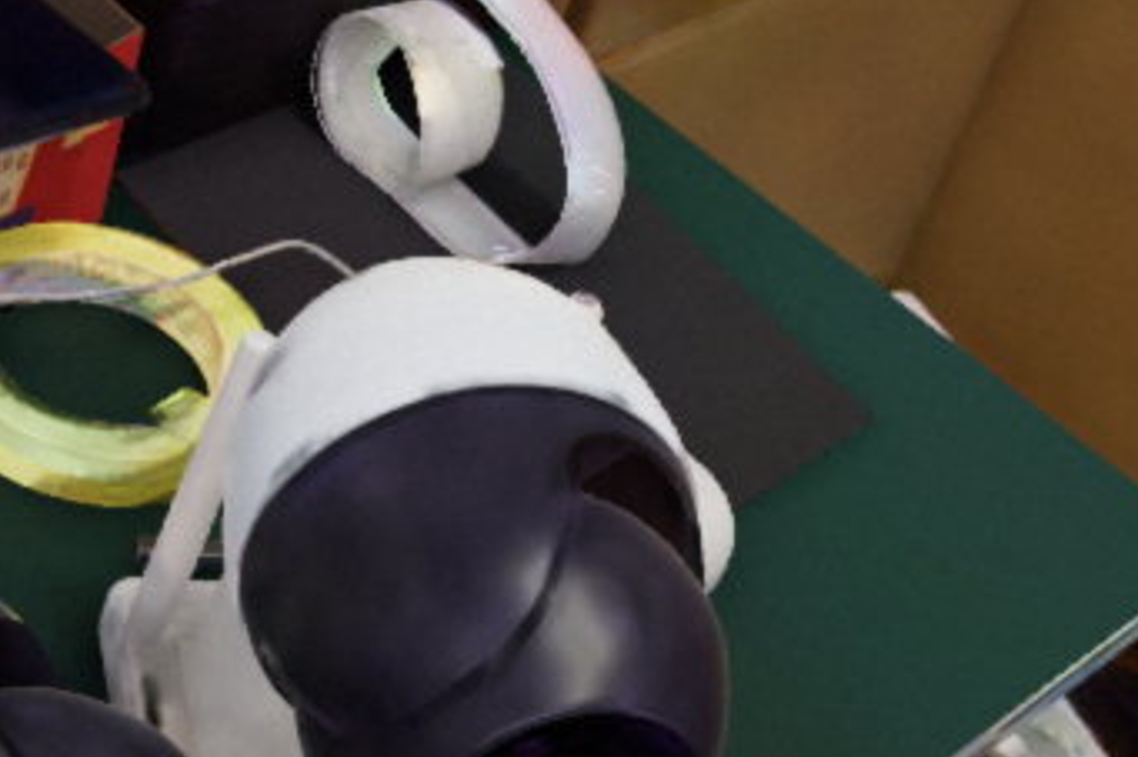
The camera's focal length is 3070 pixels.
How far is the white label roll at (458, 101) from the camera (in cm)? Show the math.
Physical size ≈ 8.9 cm
Edge pixels: (370, 176), (560, 17)
Size in pixels = √((560 − 370)² + (176 − 17)²) = 248 px
Distance = focal length × physical size ÷ size in pixels = 3070 × 8.9 ÷ 248 = 110.2 cm
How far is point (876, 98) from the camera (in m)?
1.605
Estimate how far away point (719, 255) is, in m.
1.106
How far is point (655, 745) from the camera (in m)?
0.676
